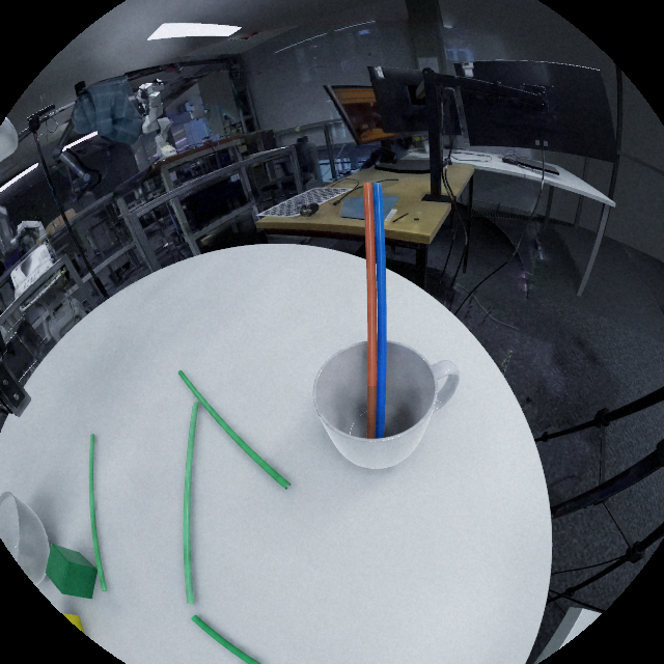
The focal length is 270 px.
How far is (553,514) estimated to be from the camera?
213mm

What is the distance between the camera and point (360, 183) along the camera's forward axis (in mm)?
1049

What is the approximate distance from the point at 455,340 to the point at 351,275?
230mm

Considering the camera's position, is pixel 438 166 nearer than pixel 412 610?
No

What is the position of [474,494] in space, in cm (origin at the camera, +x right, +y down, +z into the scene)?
(13.2, 15.0, 19.2)

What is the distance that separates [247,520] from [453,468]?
0.205 metres

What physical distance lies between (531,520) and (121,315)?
86.0cm

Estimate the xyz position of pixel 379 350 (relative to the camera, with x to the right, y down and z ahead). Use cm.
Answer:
(3.8, 1.5, 21.5)

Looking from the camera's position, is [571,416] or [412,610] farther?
[571,416]

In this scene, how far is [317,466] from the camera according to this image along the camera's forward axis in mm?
244

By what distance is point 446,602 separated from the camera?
125 millimetres

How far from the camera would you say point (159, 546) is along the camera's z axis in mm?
181

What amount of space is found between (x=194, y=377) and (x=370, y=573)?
33.6cm

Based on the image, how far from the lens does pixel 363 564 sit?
0.167 m

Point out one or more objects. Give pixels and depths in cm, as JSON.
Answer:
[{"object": "blue straw", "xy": [382, 323], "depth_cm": 21.1}, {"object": "green straw", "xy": [91, 441], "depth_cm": 27.6}]

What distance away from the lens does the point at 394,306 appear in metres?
0.400

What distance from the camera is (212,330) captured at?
17.00 inches
